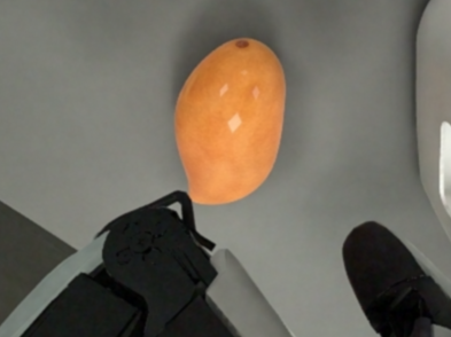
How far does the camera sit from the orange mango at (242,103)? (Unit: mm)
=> Roughly 182 mm from the viewpoint.
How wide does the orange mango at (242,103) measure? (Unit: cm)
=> That'd be about 6 cm.
